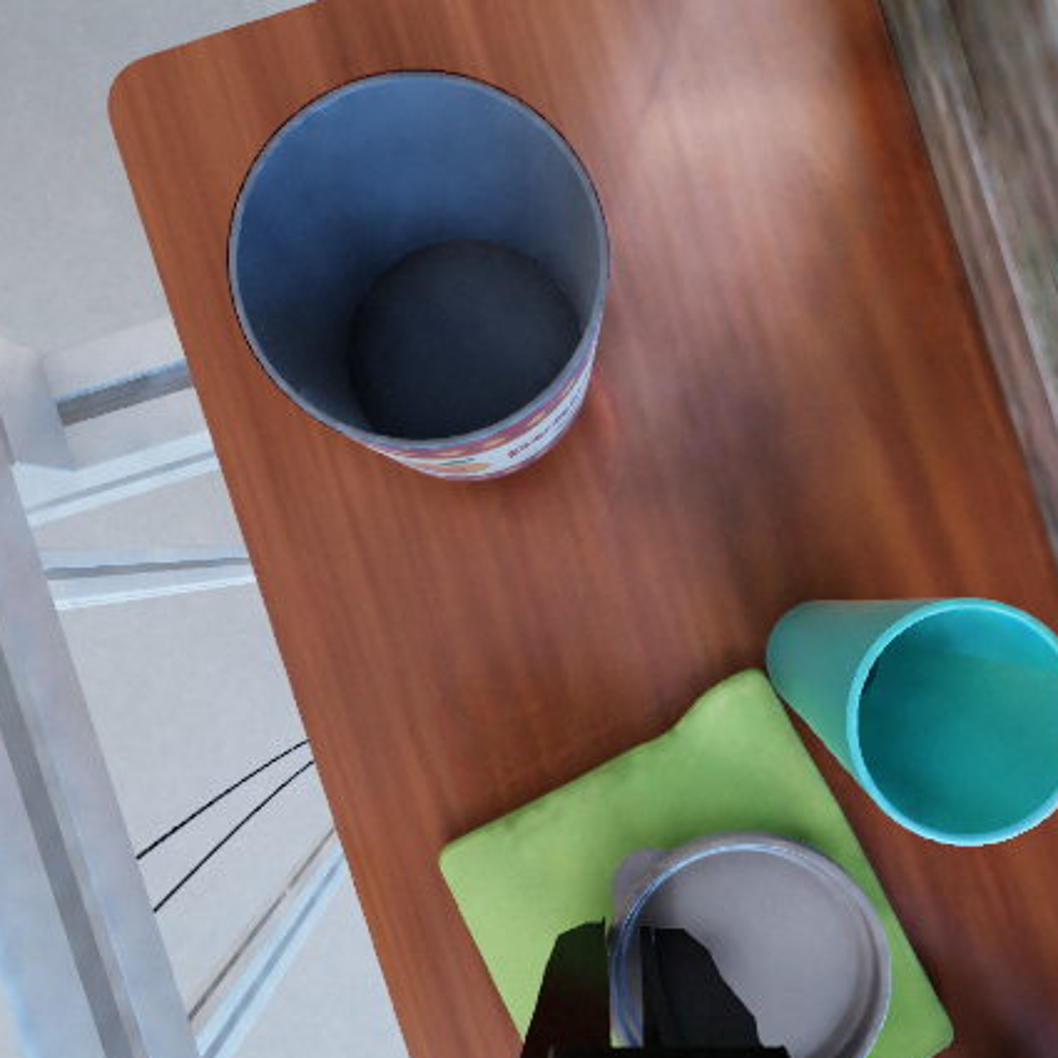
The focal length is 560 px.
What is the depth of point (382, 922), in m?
0.14
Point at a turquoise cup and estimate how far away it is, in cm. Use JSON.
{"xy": [944, 735], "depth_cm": 11.8}
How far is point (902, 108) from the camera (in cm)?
14.8
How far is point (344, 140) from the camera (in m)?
0.10
